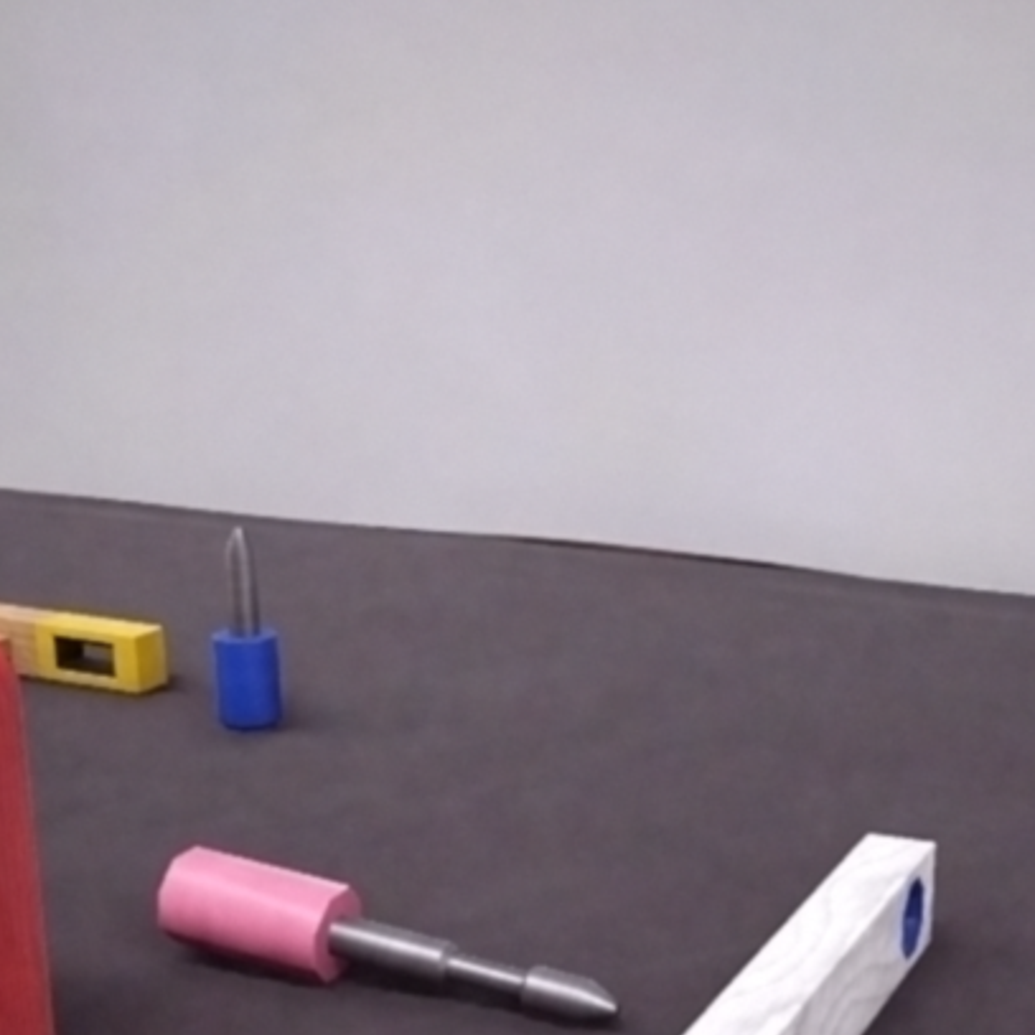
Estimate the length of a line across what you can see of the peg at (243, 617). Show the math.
Actual size ≈ 5.2 cm
Edge pixels: (237, 526), (251, 729)
Size in the image = √((251 - 237)² + (729 - 526)²) = 203 px
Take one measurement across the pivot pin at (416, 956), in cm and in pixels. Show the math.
Actual size ≈ 9.0 cm
Edge pixels: (163, 887), (620, 1012)
Size in the image = √((620 - 163)² + (1012 - 887)²) = 474 px
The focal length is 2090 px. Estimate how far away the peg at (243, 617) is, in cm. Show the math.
Distance = focal length × actual size / size in the image = 2090 × 5.2 / 203 = 53.5 cm
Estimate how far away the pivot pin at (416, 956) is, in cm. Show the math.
Distance = focal length × actual size / size in the image = 2090 × 9.0 / 474 = 39.7 cm
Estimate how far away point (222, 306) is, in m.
0.81
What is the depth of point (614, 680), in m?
0.58
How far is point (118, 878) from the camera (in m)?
0.44
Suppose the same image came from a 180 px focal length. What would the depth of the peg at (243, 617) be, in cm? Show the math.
Distance = focal length × actual size / size in the image = 180 × 5.2 / 203 = 4.6 cm
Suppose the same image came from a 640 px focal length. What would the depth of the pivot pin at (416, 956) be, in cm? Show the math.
Distance = focal length × actual size / size in the image = 640 × 9.0 / 474 = 12.2 cm
